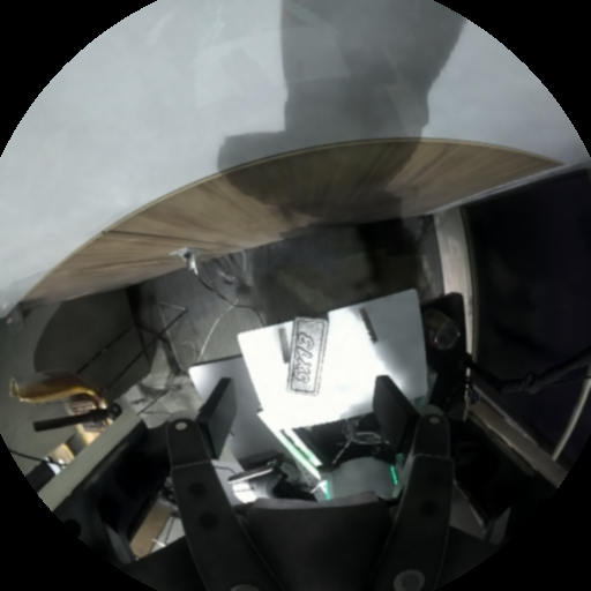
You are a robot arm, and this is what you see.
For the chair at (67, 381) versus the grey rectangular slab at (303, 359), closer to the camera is the grey rectangular slab.
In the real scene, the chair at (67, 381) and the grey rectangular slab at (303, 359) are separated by 0.76 meters, point to point.
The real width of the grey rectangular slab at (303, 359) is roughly 0.05 meters.
